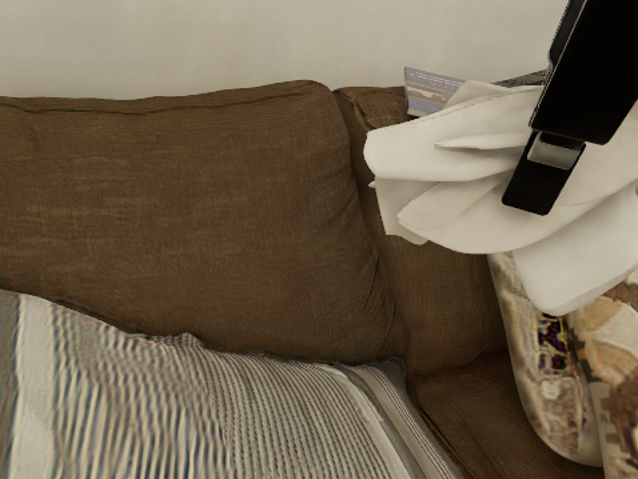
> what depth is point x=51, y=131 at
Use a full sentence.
Looking through the camera, point x=51, y=131 is about 45.1 cm away.
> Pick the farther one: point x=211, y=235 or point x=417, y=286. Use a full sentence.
Comparing point x=417, y=286 and point x=211, y=235, the more distant object is point x=417, y=286.
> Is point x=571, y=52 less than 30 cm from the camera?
yes
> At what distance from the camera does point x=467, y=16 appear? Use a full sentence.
The distance between the lens and point x=467, y=16 is 94.1 cm.
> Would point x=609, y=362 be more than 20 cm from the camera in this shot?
yes
